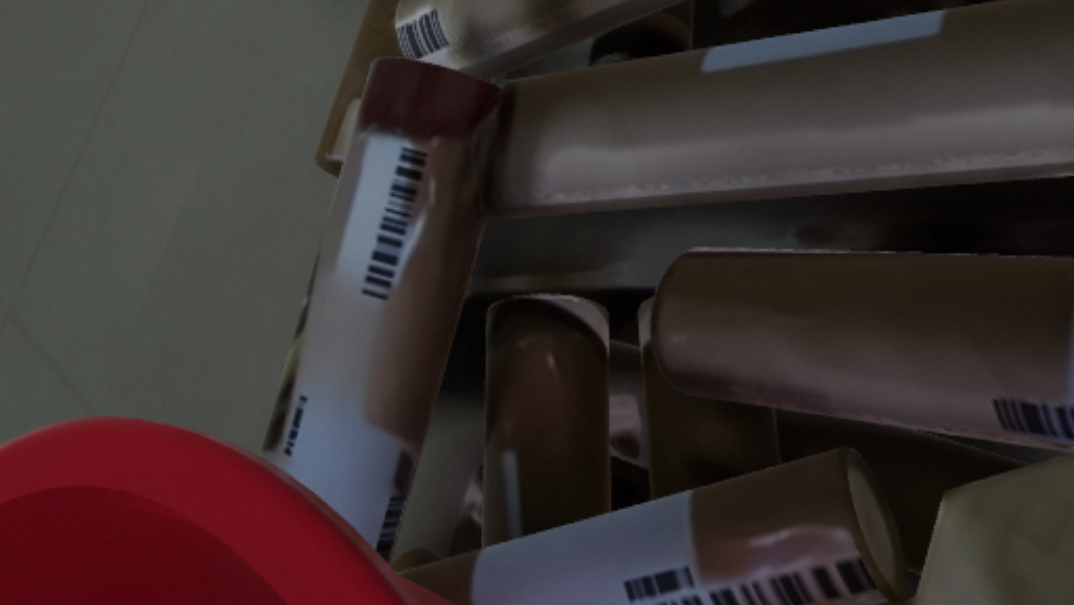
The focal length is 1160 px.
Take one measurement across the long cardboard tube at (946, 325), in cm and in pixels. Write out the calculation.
True size ≈ 5.3 cm
Endpoints: (942, 432), (950, 253)
Size in the image = √((950 − 942)² + (432 − 253)²) = 179 px
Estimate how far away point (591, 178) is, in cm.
40.2
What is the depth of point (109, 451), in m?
0.30
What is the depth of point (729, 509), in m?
0.35
